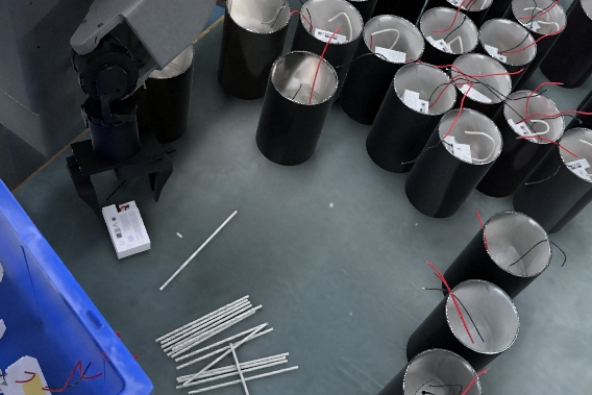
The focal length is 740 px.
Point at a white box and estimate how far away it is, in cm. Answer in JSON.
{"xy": [131, 232], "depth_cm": 100.2}
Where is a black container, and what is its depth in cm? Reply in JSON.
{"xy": [515, 264], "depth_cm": 104.4}
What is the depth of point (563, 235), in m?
1.18
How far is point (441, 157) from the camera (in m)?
1.03
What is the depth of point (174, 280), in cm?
100.2
